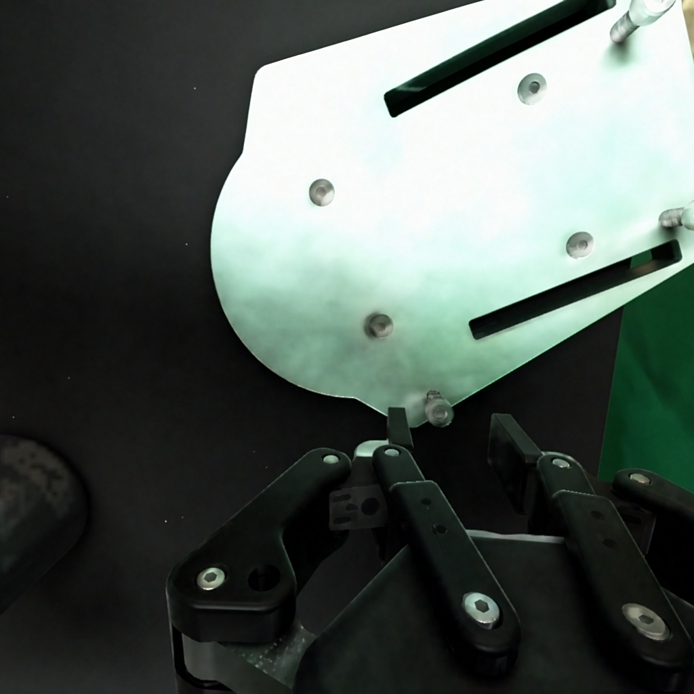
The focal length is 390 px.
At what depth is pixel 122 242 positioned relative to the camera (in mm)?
218

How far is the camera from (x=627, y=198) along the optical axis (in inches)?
6.84

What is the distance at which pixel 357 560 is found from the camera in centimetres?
25.5

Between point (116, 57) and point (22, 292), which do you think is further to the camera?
point (22, 292)

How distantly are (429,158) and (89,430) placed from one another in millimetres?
257

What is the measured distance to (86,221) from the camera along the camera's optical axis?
21.6 centimetres

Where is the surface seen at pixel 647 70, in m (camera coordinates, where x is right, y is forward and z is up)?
(0.126, 0.162, 0.116)

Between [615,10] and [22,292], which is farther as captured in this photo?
[22,292]

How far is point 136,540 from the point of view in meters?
0.266

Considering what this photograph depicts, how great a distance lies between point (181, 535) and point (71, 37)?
0.959 feet

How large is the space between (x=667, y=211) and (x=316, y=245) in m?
0.159

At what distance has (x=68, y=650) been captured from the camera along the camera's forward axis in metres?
0.295

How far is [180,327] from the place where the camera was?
0.744ft

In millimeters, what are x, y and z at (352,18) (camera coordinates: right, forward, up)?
(2, 184, 156)

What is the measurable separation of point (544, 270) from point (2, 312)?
307 mm

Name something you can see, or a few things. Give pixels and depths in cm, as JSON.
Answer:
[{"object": "metal plate", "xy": [461, 191], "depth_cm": 17.8}, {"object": "bolt", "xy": [444, 411], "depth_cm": 18.3}]

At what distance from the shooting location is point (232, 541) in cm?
8.0

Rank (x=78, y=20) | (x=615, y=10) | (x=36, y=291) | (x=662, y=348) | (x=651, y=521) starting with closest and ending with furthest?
(x=651, y=521), (x=615, y=10), (x=78, y=20), (x=36, y=291), (x=662, y=348)
